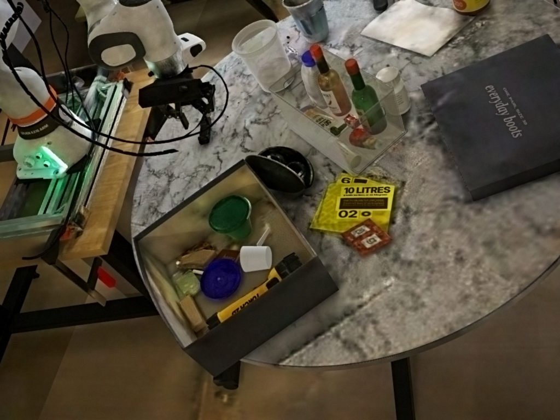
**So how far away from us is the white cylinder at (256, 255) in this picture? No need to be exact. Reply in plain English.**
It's roughly 46 inches from the lens.

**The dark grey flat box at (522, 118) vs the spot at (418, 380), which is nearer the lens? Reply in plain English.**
Should be the dark grey flat box at (522, 118).

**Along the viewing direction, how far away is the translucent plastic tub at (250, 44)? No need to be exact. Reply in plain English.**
Roughly 59 inches.

